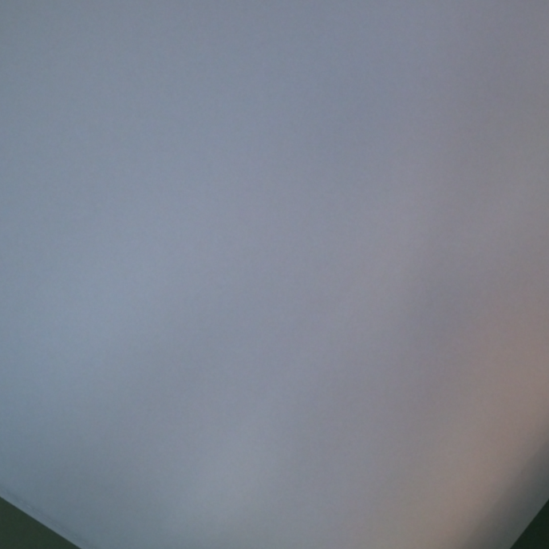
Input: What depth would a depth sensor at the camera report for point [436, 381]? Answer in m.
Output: 2.18
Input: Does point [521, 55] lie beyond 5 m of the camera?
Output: no
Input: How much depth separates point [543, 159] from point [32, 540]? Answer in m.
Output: 1.53
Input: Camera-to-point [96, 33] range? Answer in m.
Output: 1.74
